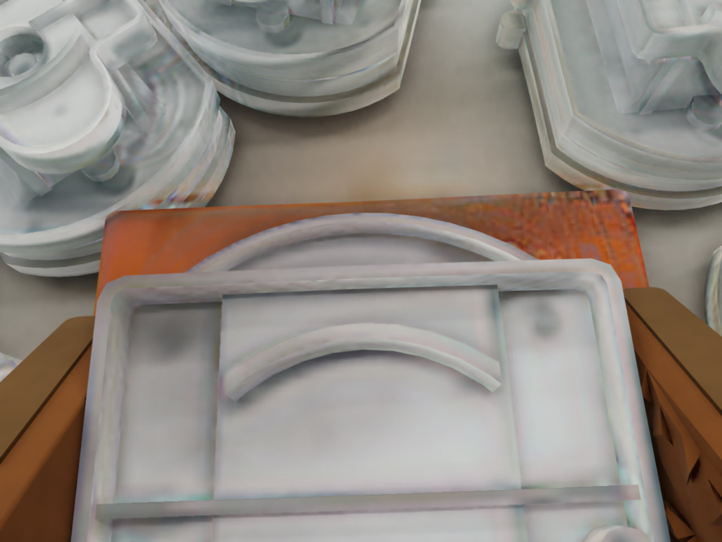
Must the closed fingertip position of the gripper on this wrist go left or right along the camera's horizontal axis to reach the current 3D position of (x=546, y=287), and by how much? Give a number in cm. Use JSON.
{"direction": "right", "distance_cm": 1.7}

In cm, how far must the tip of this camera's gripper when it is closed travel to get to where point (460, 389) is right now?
1.4

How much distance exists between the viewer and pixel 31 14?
4.40 inches

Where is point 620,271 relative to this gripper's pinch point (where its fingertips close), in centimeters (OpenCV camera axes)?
(4.7, -0.9, 4.9)

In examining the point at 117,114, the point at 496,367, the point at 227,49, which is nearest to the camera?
the point at 496,367

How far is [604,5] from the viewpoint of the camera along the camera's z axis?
0.449 feet

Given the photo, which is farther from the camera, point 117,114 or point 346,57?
point 346,57

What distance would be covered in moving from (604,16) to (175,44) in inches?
3.67

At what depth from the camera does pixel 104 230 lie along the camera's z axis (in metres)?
0.12

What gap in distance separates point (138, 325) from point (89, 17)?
0.08m

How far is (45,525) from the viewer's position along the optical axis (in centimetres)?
4.4

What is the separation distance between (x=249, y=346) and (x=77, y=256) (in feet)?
0.31

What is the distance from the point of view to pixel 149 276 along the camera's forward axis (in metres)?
0.05

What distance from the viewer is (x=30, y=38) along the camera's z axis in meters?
0.11

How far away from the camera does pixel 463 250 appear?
0.08m

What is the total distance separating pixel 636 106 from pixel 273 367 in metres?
0.11

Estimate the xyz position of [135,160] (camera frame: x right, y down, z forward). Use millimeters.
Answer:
(-46, -23, 128)

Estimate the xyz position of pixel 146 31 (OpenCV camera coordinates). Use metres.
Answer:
(-0.038, -0.042, 0.110)

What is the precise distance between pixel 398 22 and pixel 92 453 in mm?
113

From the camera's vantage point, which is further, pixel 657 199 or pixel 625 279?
pixel 657 199

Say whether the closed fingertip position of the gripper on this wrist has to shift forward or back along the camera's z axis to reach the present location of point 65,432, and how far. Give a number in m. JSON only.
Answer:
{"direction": "back", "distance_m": 0.017}

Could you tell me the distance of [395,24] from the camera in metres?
0.13

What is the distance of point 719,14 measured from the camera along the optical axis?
105 millimetres

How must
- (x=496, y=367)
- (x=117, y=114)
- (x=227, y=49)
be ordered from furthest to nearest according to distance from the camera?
(x=227, y=49) > (x=117, y=114) > (x=496, y=367)

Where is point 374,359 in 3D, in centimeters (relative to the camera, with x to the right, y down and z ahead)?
(0.1, 0.8, 5.4)

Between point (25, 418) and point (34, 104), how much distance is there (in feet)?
0.25

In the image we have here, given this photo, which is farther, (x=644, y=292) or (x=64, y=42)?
(x=64, y=42)
